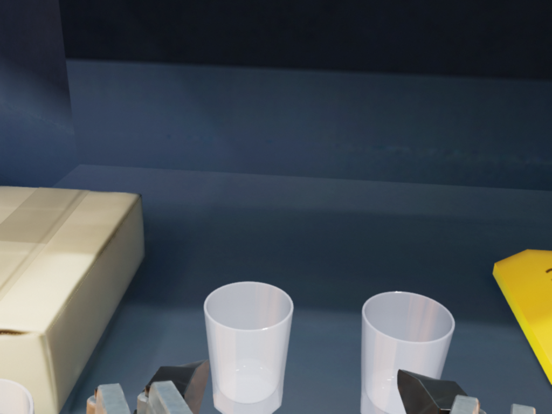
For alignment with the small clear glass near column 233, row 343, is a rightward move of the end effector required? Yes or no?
no
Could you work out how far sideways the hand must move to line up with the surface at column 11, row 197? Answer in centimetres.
For the surface at column 11, row 197: 23.6 cm to the left.
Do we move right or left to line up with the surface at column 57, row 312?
My answer: left.
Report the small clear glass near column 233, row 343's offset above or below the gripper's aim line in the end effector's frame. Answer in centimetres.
The TCP, moving up or down in the end effector's frame to center on the small clear glass near column 233, row 343, needs to go 1.0 cm down.
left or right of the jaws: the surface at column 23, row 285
Left for the surface at column 23, row 285.
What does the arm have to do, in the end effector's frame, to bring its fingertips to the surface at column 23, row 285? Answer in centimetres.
In the end effector's own frame, reaching the surface at column 23, row 285 takes a move of 16.9 cm to the left, 1.3 cm up and 12.4 cm forward.
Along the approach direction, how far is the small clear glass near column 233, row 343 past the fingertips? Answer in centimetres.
Approx. 7.9 cm.
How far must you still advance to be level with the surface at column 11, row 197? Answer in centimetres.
24.6 cm along the approach axis.
